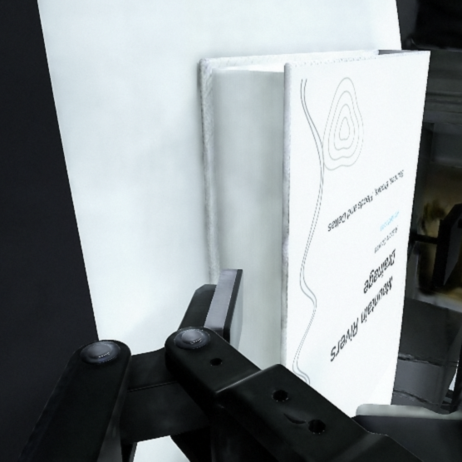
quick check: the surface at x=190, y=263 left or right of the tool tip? left
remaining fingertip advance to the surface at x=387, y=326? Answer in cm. 15.8
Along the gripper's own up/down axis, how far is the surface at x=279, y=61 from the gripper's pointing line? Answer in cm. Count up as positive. 7.1
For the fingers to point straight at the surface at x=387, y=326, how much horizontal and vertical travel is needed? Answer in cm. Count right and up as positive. [4.6, -11.3]
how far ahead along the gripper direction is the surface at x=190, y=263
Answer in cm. 3.2
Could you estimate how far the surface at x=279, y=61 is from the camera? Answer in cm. 21.9
